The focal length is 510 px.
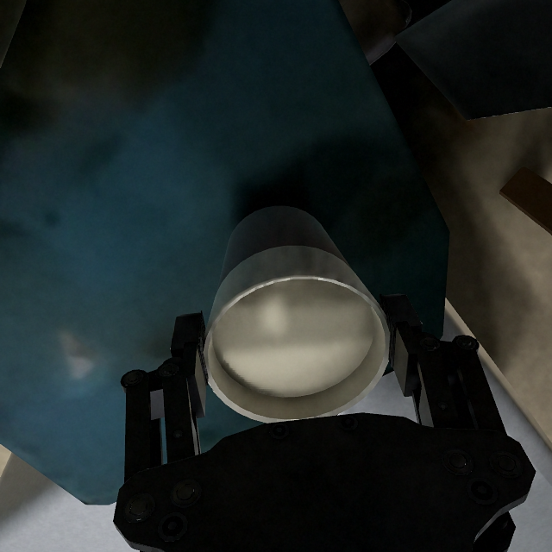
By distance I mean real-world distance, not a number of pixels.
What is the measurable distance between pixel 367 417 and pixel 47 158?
0.17 m

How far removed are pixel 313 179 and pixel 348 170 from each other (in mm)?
16

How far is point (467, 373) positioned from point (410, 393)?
2.2 centimetres

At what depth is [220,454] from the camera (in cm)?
11.7

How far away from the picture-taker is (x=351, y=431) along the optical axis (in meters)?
0.12

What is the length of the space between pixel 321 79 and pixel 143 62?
0.07 m

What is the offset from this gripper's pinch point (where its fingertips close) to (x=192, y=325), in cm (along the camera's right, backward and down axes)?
(-3.2, 1.4, 0.1)

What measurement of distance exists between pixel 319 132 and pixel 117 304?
129 mm

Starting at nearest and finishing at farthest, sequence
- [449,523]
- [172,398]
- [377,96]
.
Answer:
[449,523], [172,398], [377,96]

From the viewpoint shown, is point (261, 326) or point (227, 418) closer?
point (261, 326)

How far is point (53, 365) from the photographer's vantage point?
0.882 feet

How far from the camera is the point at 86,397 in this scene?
28.2cm

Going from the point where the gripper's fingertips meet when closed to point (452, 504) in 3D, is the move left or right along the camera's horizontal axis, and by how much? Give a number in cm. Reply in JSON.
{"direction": "right", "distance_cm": 3.0}

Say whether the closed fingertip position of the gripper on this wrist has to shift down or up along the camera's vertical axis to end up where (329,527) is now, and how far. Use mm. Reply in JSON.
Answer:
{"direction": "down", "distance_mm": 36}

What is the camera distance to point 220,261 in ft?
0.81

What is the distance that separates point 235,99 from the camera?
208 millimetres

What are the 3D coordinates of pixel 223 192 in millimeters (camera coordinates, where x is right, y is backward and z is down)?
(-23, -228, -37)

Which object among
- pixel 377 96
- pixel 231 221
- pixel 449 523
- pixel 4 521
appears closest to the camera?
pixel 449 523

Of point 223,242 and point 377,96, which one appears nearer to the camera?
point 377,96

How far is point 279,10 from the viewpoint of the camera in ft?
0.63

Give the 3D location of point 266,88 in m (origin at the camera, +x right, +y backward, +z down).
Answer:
(-0.004, -0.207, -0.077)

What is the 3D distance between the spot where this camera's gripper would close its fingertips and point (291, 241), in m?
0.03

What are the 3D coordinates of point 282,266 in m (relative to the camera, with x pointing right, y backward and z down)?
(0.002, -0.155, -0.003)

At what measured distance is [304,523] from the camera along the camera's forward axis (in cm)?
10.2

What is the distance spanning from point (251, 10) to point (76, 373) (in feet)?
0.65

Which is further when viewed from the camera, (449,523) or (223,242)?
(223,242)

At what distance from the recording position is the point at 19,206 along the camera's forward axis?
0.22 meters
